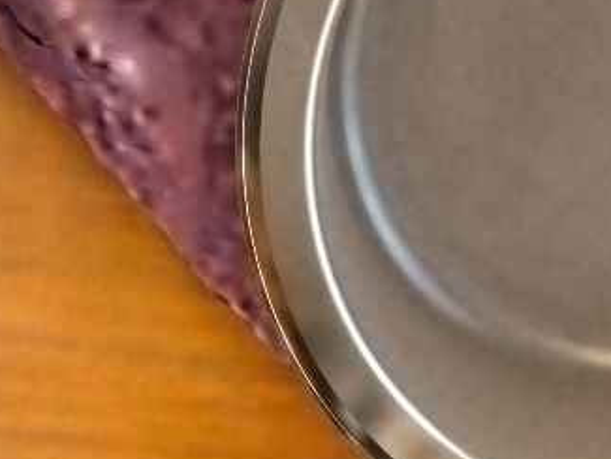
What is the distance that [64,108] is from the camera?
0.580 ft

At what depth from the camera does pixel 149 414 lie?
203 mm

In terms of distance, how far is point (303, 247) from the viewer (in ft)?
0.477

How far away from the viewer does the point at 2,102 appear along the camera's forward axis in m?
0.188

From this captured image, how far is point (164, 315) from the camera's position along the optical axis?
0.197m

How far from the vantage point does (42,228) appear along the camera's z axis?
7.62 inches

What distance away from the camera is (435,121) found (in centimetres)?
17.6

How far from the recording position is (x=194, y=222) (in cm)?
18.2

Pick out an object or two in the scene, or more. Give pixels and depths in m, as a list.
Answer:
- silver pot [583, 260]: 0.182 m
